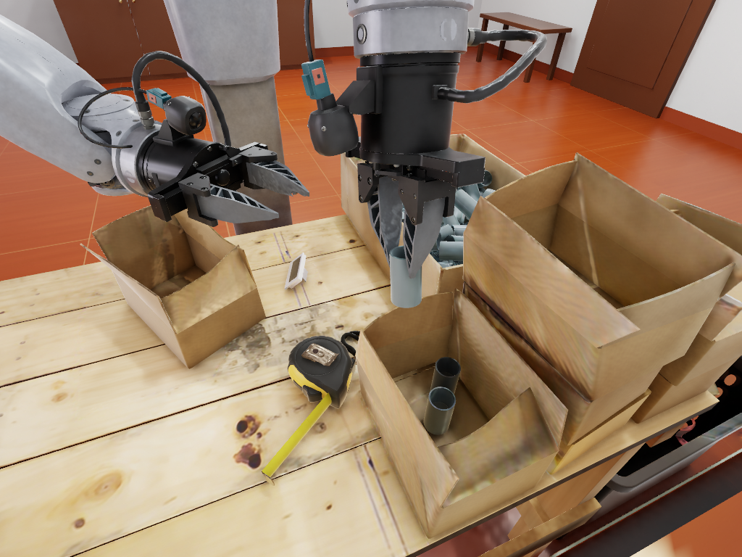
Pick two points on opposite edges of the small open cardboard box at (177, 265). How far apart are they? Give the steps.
Actual size ≈ 22.4 cm
Edges: (133, 211), (235, 338)
Size in the image = √((235 − 133)² + (338 − 211)²) = 163 px
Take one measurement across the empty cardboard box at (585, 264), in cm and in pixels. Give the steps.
Actual size ≈ 21.4 cm
Edges: (492, 192), (689, 346)
Size in the image = √((689 − 492)² + (346 − 192)²) = 250 px
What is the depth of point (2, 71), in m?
0.368
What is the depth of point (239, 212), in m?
0.358
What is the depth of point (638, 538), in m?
0.954
